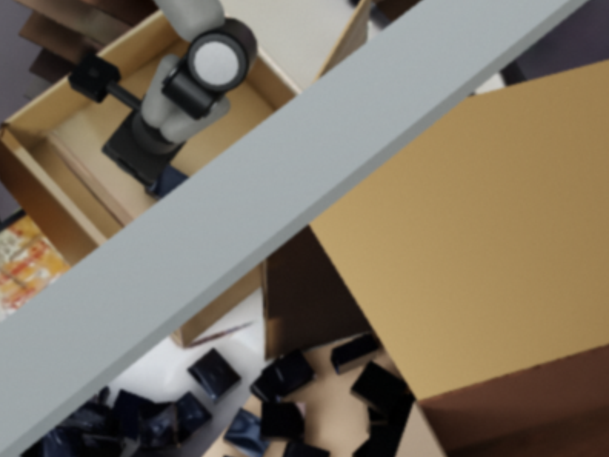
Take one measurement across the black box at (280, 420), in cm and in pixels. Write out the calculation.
Actual size ≈ 5.1 cm
Edges: (260, 420), (304, 422)
Size in pixels = √((304 - 260)² + (422 - 420)²) = 44 px
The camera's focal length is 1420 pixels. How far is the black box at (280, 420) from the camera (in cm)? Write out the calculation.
Depth = focal length × actual size / size in pixels = 1420 × 5.1 / 44 = 164.6 cm
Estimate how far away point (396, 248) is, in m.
1.169
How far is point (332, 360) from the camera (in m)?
1.703
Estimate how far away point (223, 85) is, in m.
1.425
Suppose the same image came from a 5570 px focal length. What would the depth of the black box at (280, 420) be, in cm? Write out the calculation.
Depth = focal length × actual size / size in pixels = 5570 × 5.1 / 44 = 645.6 cm
